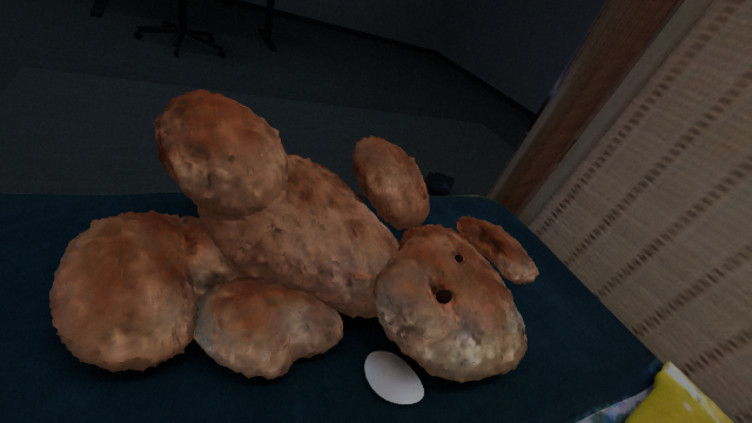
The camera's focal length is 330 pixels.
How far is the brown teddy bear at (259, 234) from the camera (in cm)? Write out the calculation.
Actual size ≈ 35.4 cm
Edge pixels: (90, 227), (522, 247)
Size in the image = sqrt((522 - 90)^2 + (247 - 227)^2) = 432 px
Depth = focal length * actual size / size in the image = 330 * 35.4 / 432 = 27.0 cm
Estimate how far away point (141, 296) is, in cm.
21.7
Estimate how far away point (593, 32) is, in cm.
49.8
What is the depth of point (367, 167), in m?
0.30
